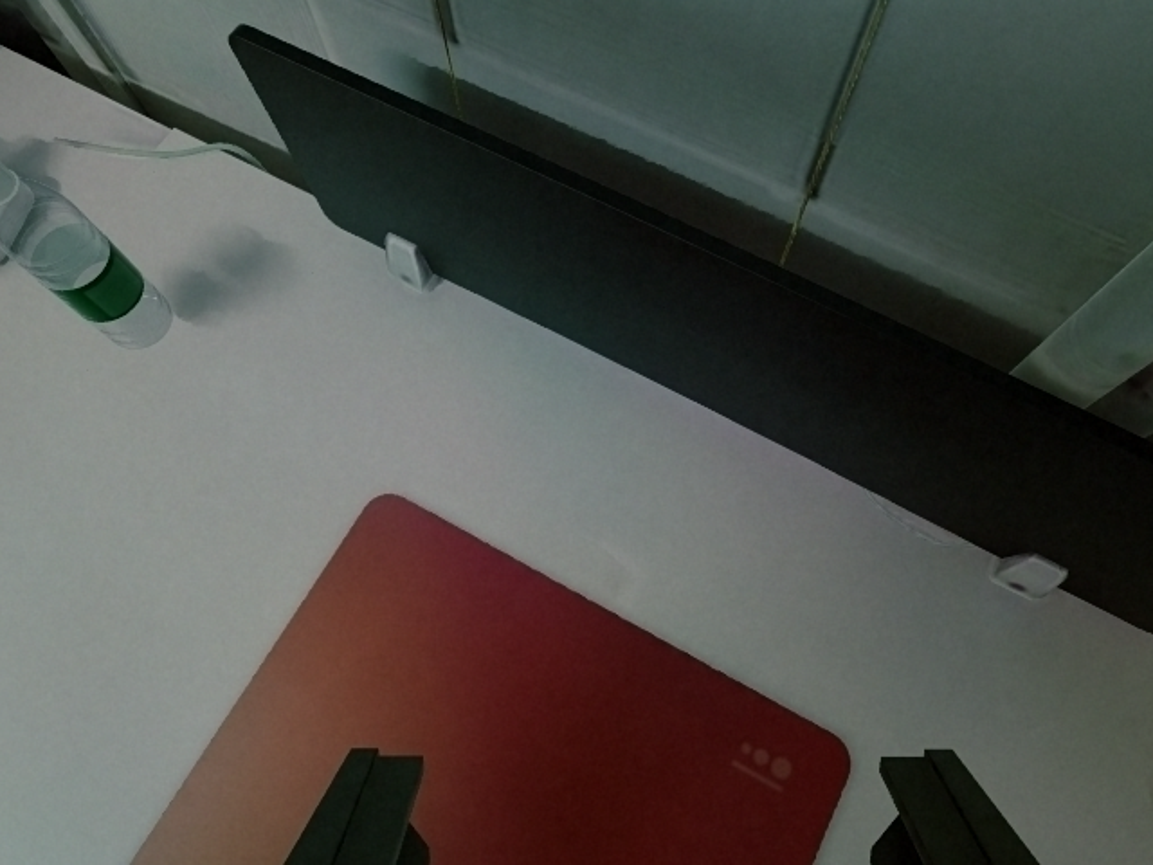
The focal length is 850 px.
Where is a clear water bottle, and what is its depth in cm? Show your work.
Location: (72, 253)
Edge pixels: (51, 291), (106, 237)
Apparent size = sqrt((106 - 51)^2 + (291 - 237)^2) = 77 px
Actual size ≈ 5.9 cm
Distance from the camera = focal length * actual size / apparent size = 850 * 5.9 / 77 = 65.1 cm
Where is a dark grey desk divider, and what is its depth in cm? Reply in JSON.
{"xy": [1119, 527], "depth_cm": 56.2}
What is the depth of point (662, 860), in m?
0.637
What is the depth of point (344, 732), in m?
0.666
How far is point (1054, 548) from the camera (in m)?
0.639
